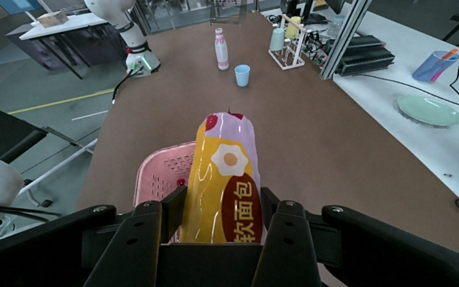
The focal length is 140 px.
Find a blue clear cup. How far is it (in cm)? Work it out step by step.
Location: (427, 67)
Opposite edges: (428, 56), (440, 71)
Size in the image = √((440 - 428)² + (71 - 56)²) = 19 px
Physical size ≈ 8.0 cm
Depth = focal length · physical size / size in the image = 140 · 8.0 / 19 = 58.9 cm
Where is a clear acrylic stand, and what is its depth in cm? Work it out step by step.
Location: (227, 3)
Opposite edges: (209, 14), (247, 14)
Size in the image = 247 - 209 = 38 px
Physical size ≈ 33.0 cm
Depth = focal length · physical size / size in the image = 140 · 33.0 / 38 = 121.6 cm
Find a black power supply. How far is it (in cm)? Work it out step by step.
Location: (362, 63)
Opposite edges: (362, 49), (367, 72)
Size in the image = √((367 - 362)² + (72 - 49)²) = 24 px
Physical size ≈ 12.7 cm
Depth = focal length · physical size / size in the image = 140 · 12.7 / 24 = 74.1 cm
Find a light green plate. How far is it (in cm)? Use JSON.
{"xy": [425, 106], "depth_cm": 57.9}
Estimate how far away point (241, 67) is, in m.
0.744
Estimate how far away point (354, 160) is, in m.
0.490
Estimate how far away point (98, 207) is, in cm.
6.5
